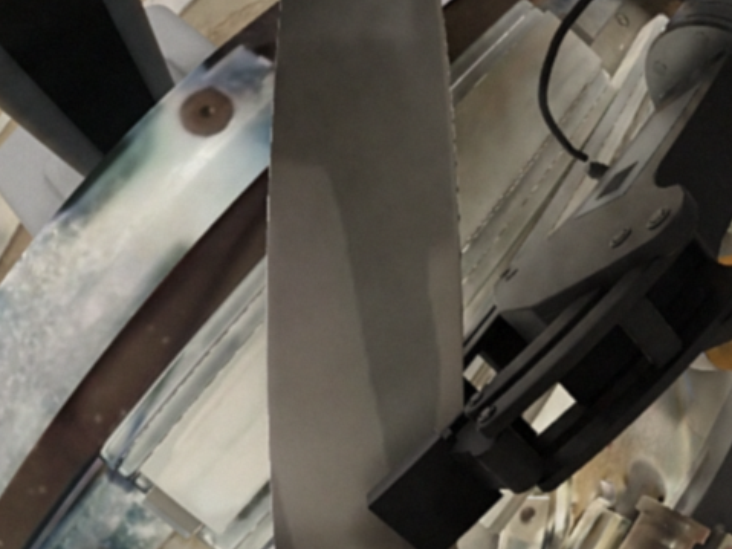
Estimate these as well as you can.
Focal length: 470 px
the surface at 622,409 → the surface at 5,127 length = 1.40 m
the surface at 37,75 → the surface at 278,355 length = 0.39 m
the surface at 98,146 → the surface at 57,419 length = 0.39 m
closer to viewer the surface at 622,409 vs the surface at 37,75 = the surface at 622,409
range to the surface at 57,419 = 0.19 m
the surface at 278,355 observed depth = 0.09 m
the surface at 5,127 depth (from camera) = 0.95 m
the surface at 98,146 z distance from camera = 0.47 m
